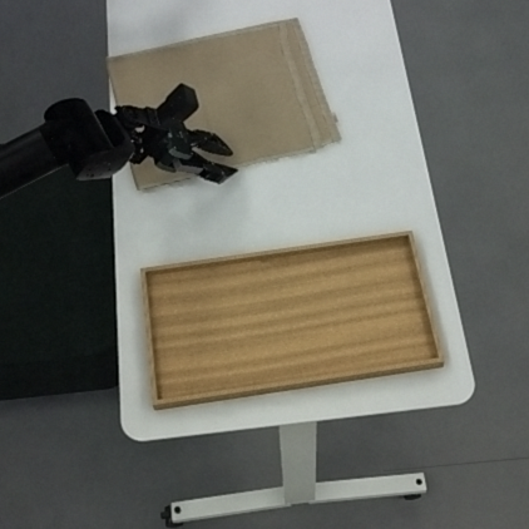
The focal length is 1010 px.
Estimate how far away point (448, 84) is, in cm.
304.9
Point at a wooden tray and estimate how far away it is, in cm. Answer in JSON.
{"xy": [266, 387], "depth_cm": 167.5}
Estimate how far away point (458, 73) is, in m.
3.072
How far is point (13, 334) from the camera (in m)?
2.260
